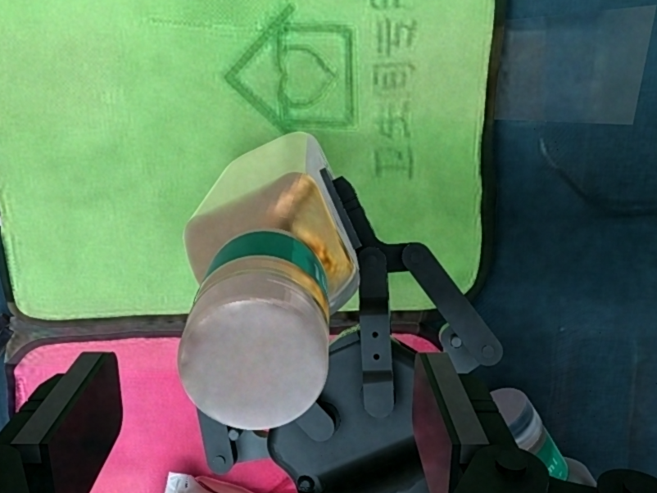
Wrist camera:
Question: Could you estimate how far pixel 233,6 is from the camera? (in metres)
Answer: 0.321m

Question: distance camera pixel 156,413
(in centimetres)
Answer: 39.6cm

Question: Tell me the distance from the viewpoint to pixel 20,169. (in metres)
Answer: 0.345m

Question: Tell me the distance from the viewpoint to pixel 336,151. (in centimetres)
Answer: 34.7cm

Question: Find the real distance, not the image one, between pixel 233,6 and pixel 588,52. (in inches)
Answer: 7.8in

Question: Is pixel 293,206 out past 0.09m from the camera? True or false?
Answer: True

